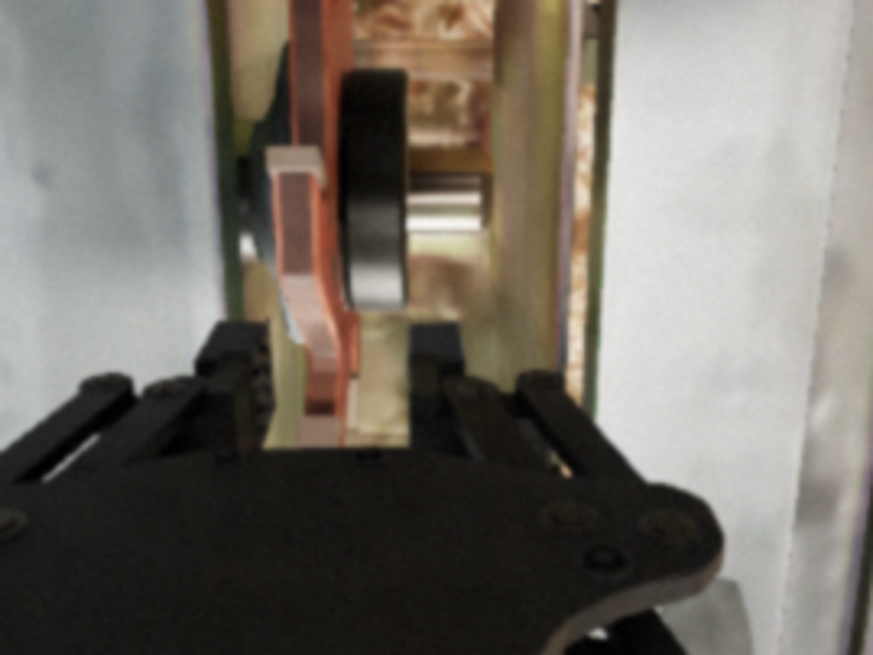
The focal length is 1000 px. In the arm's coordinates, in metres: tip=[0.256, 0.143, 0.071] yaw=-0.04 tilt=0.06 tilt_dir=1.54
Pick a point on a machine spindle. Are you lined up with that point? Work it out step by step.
Machine spindle: at (465, 179)
Going straight down, the gripper lands at: (367, 243)
Gap right in the image ≈ 0.025 m
Gap up in the image ≈ 0.012 m
Image right, in the arm's axes = (cos(yaw), sin(yaw)) = (cos(-0.04), sin(-0.04)) = (0.999, -0.040)
Image up, in the arm's axes = (-sin(yaw), cos(yaw)) = (0.040, 0.999)
Move = gap right · image right + gap up · image up = 0.025 · (0.999, -0.040) + 0.012 · (0.040, 0.999) = (0.025, 0.011) m
New position = tip + move = (0.256, 0.143) + (0.025, 0.011) = (0.281, 0.154) m
Distance to move = √(0.025² + 0.011²) = 0.027 m
Lined up (within 0.02 m)? 0.027 ≥ 0.02, so no
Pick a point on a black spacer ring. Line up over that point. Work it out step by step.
Black spacer ring: at (371, 89)
Going straight down, the gripper lands at: (367, 243)
Gap right in the image ≈ 0.001 m
Gap up in the image ≈ 0.037 m
Image right, in the arm's axes = (cos(yaw), sin(yaw)) = (cos(-0.04), sin(-0.04)) = (0.999, -0.040)
Image up, in the arm's axes = (-sin(yaw), cos(yaw)) = (0.040, 0.999)
Move = gap right · image right + gap up · image up = 0.001 · (0.999, -0.040) + 0.037 · (0.040, 0.999) = (0.002, 0.037) m
New position = tip + move = (0.256, 0.143) + (0.002, 0.037) = (0.258, 0.180) m
Distance to move = √(0.002² + 0.037²) = 0.037 m
Lined up already (within 0.02 m)? 0.037 ≥ 0.02, so no
